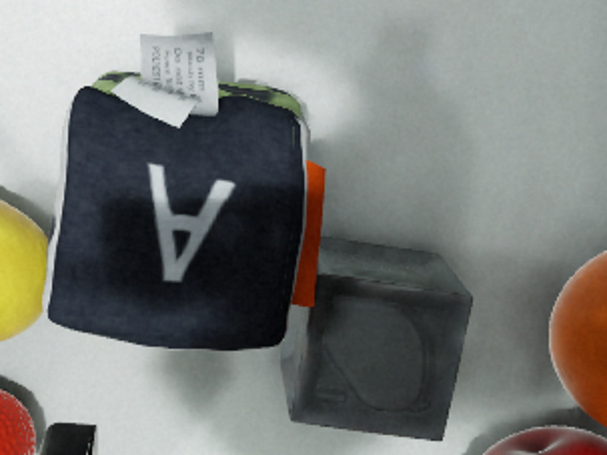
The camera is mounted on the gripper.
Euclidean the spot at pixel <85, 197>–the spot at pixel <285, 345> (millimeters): 127
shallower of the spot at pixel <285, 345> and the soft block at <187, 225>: soft block at <187, 225>
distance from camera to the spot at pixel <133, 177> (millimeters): 344
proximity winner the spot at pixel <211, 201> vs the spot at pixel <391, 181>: spot at pixel <211, 201>
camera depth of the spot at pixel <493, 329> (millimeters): 452
